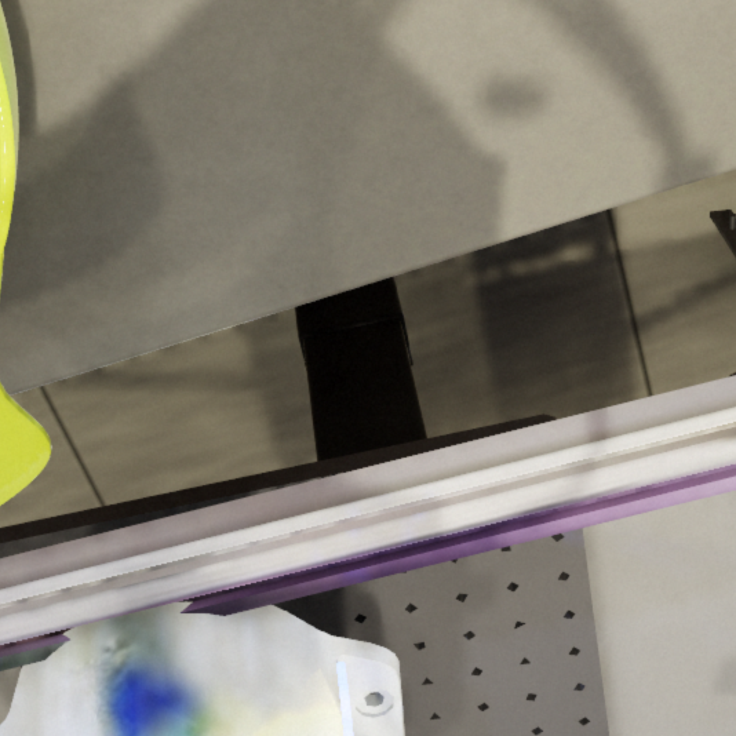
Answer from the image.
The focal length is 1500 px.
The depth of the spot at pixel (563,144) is 43.9 centimetres.
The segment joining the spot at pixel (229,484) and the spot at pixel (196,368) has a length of 86.4 centimetres.
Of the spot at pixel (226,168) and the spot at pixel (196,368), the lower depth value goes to the spot at pixel (226,168).
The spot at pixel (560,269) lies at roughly 152.2 centimetres from the camera.
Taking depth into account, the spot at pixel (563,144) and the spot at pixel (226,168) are 9.8 centimetres apart.
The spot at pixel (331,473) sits 68.4 centimetres from the camera.
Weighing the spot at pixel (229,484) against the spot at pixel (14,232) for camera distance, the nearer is the spot at pixel (14,232).
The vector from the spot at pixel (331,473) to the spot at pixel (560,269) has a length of 87.7 centimetres.
